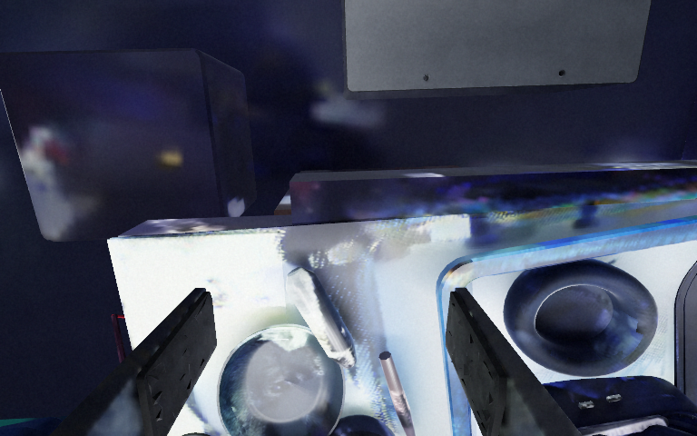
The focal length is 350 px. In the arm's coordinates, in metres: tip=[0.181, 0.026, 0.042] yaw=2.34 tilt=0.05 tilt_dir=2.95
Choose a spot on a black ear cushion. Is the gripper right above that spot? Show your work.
Black ear cushion: pixel (589, 318)
Going straight down, the gripper lands at: (332, 222)
Error right in the picture ≈ 0.189 m
Error up in the picture ≈ -0.068 m
Picture right, in the arm's axes = (cos(yaw), sin(yaw)) = (cos(2.34), sin(2.34)) = (-0.696, 0.718)
Picture up, in the arm's axes = (-sin(yaw), cos(yaw)) = (-0.718, -0.696)
Move = error right × picture right + error up × picture up = 0.189 × (-0.696, 0.718) + (-0.068) × (-0.718, -0.696) = (-0.083, 0.183) m
Target = tip + move = (0.181, 0.026) + (-0.083, 0.183) = (0.098, 0.209) m
Length of the move = √((-0.083)² + 0.183²) = 0.201 m
Lined up (within 0.02 m)? 0.201 ≥ 0.02, so no
